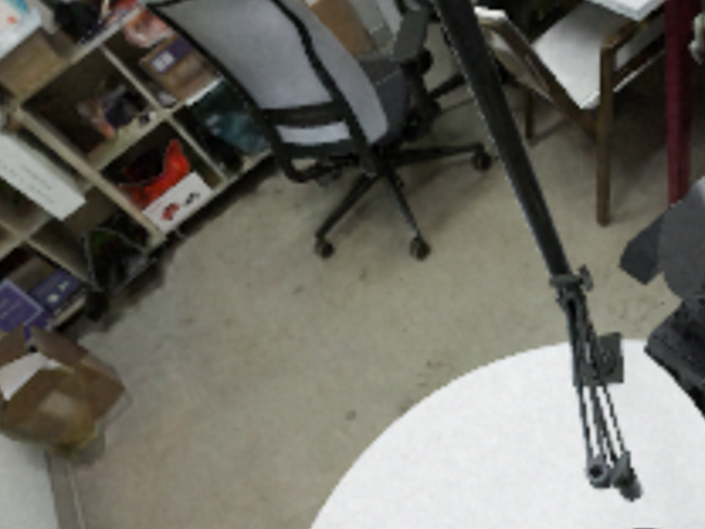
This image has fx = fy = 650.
- How far away does the desk chair located at (347, 96) sit from the point where this was shot?
- Close to 6.3 feet.
- From this vantage point, how far off is point (516, 371)?
- Somewhere near 3.2 feet.
- Give me the depth of point (198, 490).
- 6.9 feet, roughly.
- In terms of depth, which comes first from the camera: point (272, 388) or point (272, 38)?
- Point (272, 38) is in front.
- Tell me if point (205, 22) is beyond 15 feet from the camera.
- no
- How far from the camera would you say point (445, 313) is?
- 6.6 feet or so.
- Measure how far the desk chair located at (347, 96) and point (316, 428) are from each other.
- My estimate is 3.2 feet.
